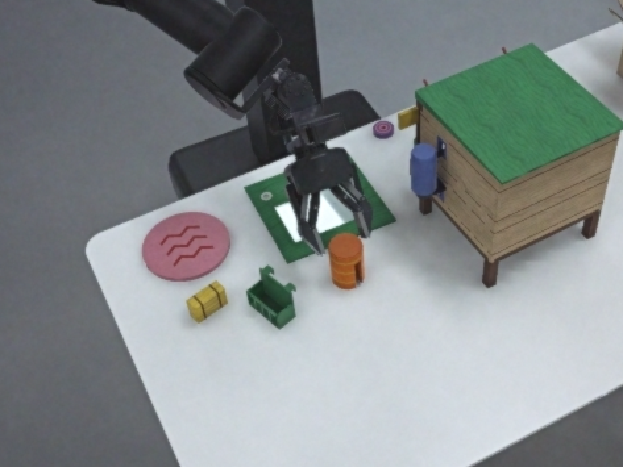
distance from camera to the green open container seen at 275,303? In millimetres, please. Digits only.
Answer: 1189
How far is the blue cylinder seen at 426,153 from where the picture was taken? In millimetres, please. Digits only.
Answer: 1114
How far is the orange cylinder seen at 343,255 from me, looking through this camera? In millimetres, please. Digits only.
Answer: 1151
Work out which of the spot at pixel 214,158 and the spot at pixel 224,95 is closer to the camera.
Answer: spot at pixel 224,95
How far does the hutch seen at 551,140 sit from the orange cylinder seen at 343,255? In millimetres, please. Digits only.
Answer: 305
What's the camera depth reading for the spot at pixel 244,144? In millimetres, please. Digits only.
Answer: 2274
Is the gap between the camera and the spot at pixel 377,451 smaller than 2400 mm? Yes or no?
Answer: yes
